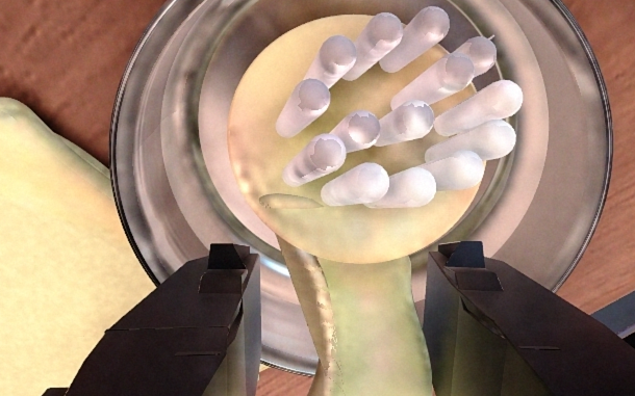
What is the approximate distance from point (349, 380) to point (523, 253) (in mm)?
56

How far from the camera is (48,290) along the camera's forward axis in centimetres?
14.7

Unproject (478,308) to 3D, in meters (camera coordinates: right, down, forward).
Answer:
(0.022, 0.015, 0.073)

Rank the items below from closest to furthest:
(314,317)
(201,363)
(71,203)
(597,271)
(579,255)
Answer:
(201,363), (314,317), (579,255), (71,203), (597,271)

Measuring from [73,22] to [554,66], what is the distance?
10.2 centimetres

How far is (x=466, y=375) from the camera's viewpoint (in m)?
0.075

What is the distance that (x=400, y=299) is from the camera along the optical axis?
0.086 meters

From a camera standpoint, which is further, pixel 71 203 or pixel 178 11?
pixel 71 203

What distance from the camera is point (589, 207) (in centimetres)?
10.6

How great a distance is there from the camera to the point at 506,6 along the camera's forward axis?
103 mm

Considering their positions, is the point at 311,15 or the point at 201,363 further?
the point at 311,15

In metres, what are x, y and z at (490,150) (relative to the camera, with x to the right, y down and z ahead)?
(0.021, -0.006, 0.065)

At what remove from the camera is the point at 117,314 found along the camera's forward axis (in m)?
0.151

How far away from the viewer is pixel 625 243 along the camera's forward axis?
0.484ft

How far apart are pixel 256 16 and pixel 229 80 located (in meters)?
0.016

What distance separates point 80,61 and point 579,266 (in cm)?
14.2

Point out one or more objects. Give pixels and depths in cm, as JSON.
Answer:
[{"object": "yellow brush", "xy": [370, 190], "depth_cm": 6.2}]

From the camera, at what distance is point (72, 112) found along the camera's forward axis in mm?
131
